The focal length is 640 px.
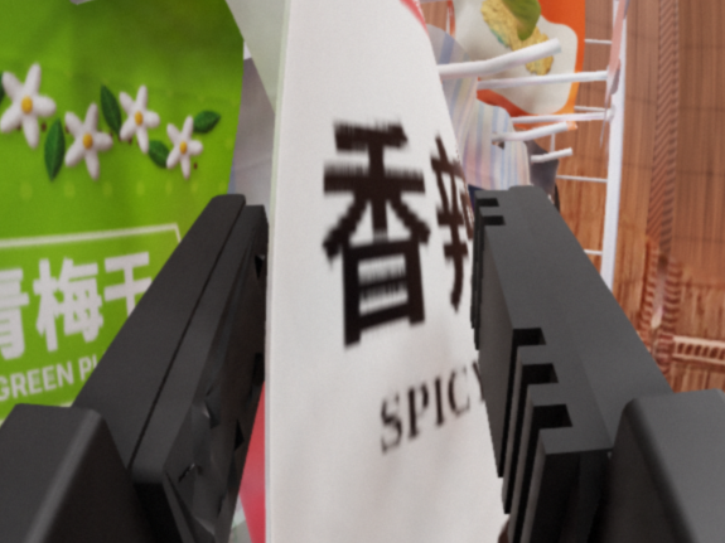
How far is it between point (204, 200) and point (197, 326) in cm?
14.0

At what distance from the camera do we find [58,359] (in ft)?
0.405

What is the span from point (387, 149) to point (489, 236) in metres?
0.018

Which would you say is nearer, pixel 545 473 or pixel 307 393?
pixel 545 473

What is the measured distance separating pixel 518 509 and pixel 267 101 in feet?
0.614

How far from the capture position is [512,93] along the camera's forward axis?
1.546 ft

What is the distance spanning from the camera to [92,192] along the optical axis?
13.5cm

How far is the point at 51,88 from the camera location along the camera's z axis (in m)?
0.121

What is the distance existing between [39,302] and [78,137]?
37 millimetres

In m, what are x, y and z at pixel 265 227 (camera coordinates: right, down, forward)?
(-0.010, -0.004, 0.065)

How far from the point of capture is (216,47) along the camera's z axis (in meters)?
0.178

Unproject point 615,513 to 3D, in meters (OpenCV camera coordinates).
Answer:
(0.014, 0.013, 0.032)

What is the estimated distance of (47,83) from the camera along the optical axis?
0.394ft

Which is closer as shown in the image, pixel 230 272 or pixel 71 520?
pixel 71 520

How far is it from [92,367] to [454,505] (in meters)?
0.090

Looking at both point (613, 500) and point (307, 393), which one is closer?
point (613, 500)

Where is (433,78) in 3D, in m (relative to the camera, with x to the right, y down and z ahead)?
(0.009, -0.026, 0.084)

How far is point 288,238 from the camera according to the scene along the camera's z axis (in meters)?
0.050

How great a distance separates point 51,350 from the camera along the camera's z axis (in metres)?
0.122

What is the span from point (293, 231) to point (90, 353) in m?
0.100

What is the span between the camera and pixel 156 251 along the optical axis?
15.8 cm
